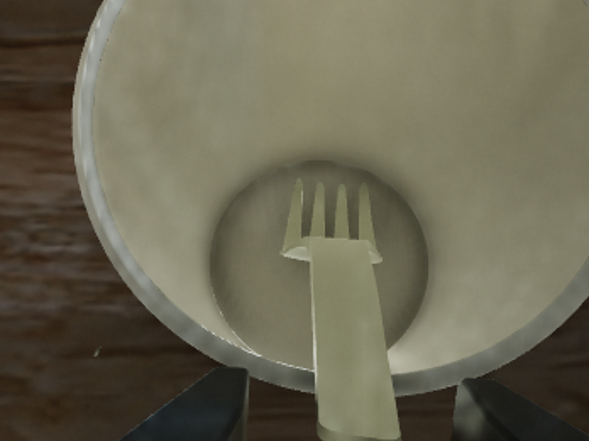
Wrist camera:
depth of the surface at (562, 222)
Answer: about 15.3 cm
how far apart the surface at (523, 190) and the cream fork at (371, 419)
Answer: about 8.9 cm
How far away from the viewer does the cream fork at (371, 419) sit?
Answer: about 10.0 cm
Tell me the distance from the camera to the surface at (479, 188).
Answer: about 19.9 cm
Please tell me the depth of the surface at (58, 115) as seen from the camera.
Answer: about 25.6 cm
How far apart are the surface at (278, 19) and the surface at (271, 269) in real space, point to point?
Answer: about 7.7 cm
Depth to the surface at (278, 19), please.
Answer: about 18.1 cm
